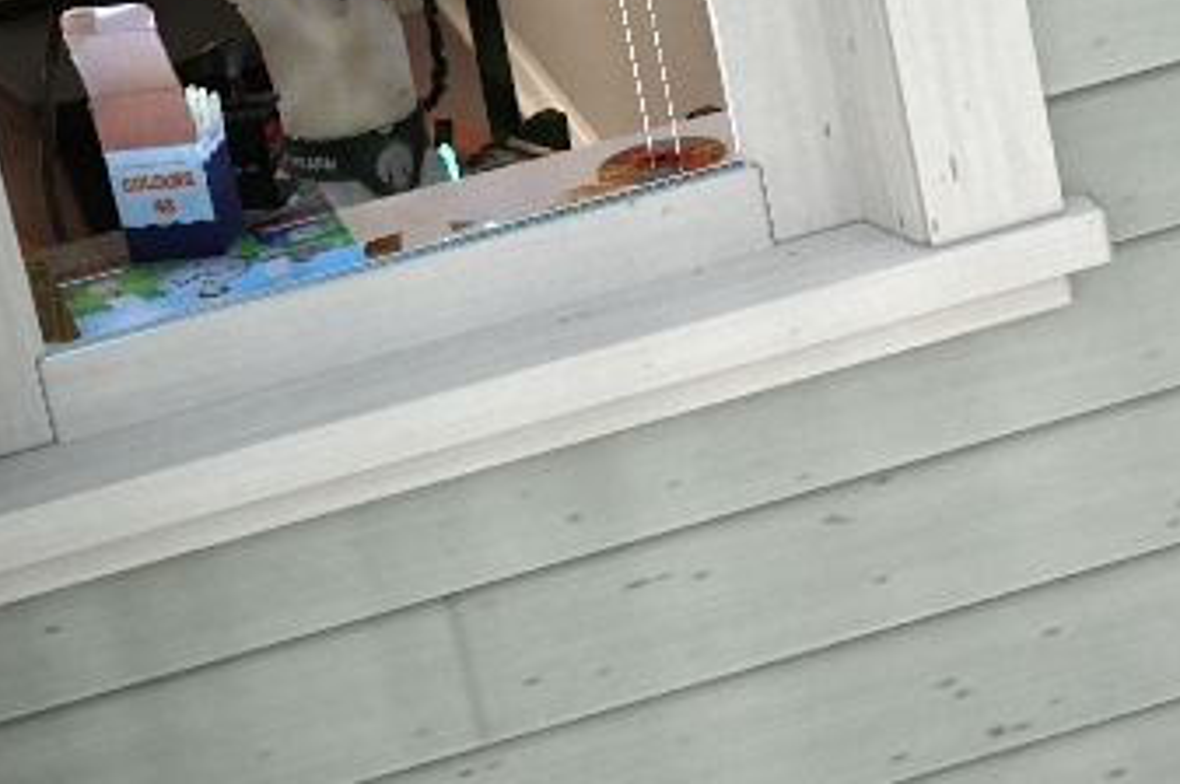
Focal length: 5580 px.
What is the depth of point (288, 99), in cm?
443.8
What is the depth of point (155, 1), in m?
4.747
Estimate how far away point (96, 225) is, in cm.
457.8
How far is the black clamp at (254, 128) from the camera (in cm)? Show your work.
Physical size ≈ 12.6 cm
Edge pixels: (228, 38), (278, 209)
Apparent size = √((278 − 228)² + (209 − 38)²) = 178 px
Distance = focal length × physical size / apparent size = 5580 × 12.6 / 178 = 395.0 cm
